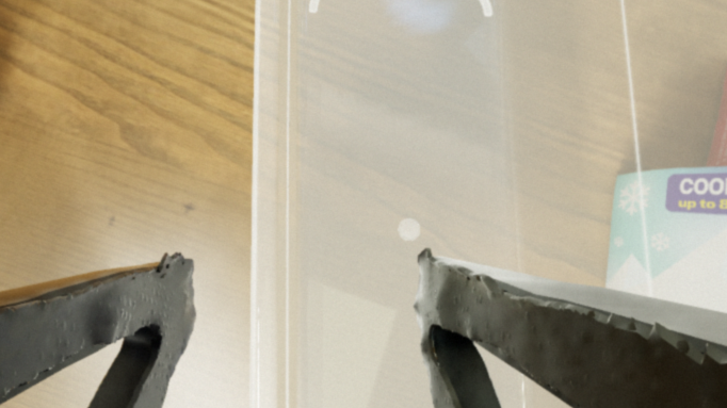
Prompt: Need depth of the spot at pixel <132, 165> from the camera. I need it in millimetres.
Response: Around 175 mm.

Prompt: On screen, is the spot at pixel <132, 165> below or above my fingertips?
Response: In the picture, the spot at pixel <132, 165> is above the fingertips.

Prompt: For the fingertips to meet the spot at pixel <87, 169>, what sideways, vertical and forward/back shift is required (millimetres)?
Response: The fingertips need to go 114 mm to the left, 1 mm up and 103 mm forward.

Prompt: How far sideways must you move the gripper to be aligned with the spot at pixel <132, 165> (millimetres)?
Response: Just about 92 mm to the left.

